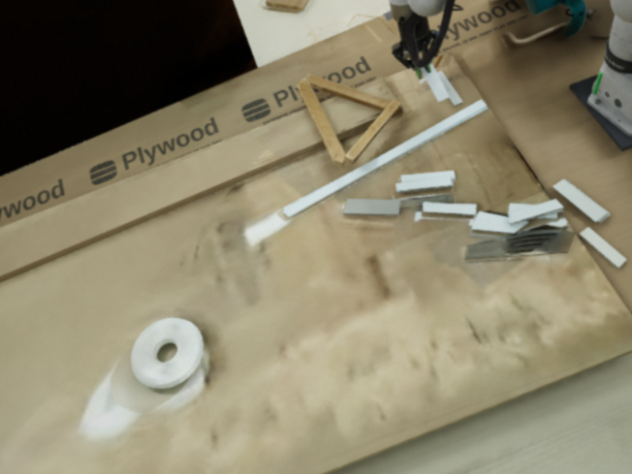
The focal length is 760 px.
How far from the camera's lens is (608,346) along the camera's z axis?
1515 millimetres

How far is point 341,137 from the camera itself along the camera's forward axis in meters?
1.97

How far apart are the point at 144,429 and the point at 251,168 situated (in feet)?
2.32

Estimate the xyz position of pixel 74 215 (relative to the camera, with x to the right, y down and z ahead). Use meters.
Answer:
(-0.634, -0.056, 1.993)

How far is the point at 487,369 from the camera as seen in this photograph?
154.1 centimetres

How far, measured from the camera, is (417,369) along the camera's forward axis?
5.161 ft

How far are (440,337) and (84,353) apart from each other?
0.82 m

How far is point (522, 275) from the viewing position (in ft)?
5.40

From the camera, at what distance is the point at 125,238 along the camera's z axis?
194.1cm

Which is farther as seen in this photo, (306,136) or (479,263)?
(306,136)

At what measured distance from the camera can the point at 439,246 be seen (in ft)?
5.68

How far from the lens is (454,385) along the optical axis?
1.54 metres

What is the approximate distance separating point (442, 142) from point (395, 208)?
0.24 m

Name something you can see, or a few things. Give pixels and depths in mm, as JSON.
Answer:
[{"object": "grey rectangular block", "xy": [364, 204], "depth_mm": 1832}, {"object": "wooden triangle", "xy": [333, 88], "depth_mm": 2038}, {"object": "white strip", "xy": [433, 82], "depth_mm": 1957}, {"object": "plywood board", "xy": [180, 177], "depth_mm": 1990}]

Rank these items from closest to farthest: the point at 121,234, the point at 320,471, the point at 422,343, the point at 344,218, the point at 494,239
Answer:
1. the point at 320,471
2. the point at 422,343
3. the point at 494,239
4. the point at 344,218
5. the point at 121,234

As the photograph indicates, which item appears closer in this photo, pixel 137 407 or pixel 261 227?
pixel 137 407

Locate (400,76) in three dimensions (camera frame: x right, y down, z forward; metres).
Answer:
(0.230, -0.437, 2.065)

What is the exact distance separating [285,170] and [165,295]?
0.44 metres
